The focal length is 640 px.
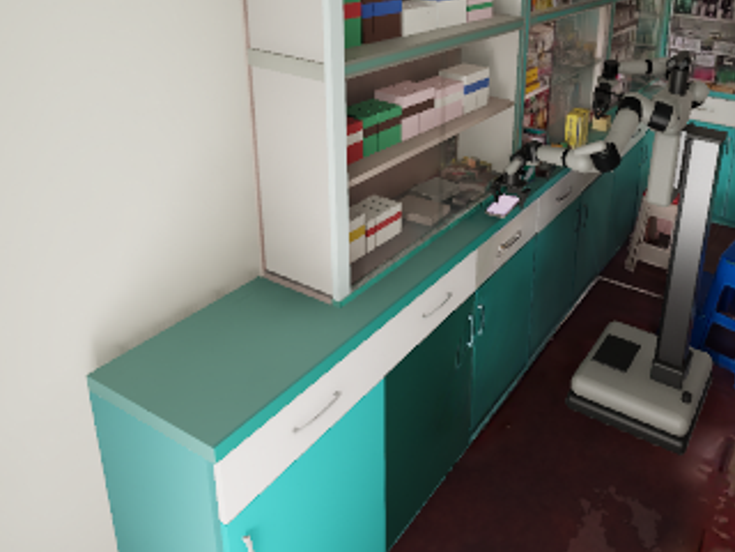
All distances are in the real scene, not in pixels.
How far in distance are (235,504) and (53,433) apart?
482 mm

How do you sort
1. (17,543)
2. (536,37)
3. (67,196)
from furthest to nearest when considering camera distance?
(536,37)
(17,543)
(67,196)

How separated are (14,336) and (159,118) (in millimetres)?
527

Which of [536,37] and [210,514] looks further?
[536,37]

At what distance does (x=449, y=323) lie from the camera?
2.13m

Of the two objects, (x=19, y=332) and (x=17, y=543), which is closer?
(x=19, y=332)

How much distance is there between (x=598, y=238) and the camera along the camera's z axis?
3258 mm

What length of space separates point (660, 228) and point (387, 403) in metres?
2.52

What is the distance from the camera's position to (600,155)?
1.83 m

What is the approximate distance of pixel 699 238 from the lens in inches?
83.66

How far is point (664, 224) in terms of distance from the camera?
3651mm

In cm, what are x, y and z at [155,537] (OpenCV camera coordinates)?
(-42.6, 54.8, 179.5)

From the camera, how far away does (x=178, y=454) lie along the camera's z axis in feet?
5.13

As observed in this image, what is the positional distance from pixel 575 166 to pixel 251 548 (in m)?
1.26

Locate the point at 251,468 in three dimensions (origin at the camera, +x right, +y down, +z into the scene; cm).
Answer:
(-20.3, 37.3, 158.0)

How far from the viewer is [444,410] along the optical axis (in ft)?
7.52

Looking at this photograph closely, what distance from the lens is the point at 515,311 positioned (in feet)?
8.47
